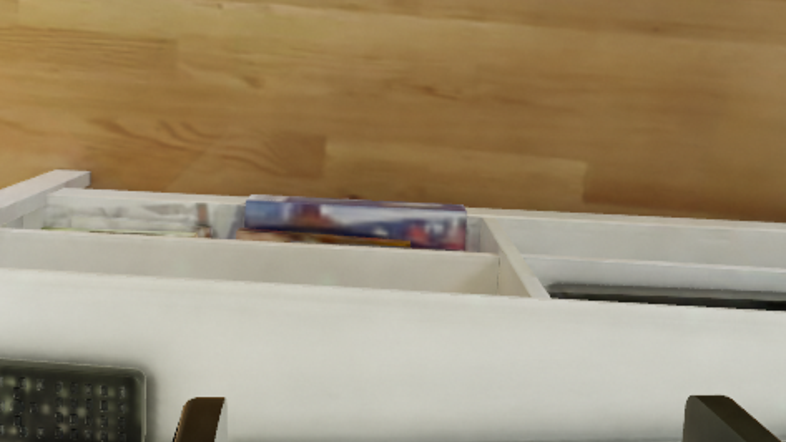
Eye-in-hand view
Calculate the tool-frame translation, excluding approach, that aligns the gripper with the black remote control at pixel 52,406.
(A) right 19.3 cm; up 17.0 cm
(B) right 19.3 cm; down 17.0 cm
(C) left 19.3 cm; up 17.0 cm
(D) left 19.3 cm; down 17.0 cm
(D)
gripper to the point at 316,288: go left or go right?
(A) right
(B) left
(B)
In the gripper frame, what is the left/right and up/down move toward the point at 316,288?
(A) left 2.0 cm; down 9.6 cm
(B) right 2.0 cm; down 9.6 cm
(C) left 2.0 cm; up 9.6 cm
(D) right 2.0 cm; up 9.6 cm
(A)
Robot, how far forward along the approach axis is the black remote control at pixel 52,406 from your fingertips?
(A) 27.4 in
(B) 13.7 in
(B)
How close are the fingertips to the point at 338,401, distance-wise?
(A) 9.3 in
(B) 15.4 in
(B)
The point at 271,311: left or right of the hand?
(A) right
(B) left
(B)
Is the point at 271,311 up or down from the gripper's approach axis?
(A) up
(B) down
(B)
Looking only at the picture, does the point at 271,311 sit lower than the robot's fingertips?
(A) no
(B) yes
(A)
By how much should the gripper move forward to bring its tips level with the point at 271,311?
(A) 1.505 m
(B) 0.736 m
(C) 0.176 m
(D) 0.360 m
(D)
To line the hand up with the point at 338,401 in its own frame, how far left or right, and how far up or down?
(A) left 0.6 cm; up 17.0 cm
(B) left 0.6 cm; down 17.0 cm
(B)
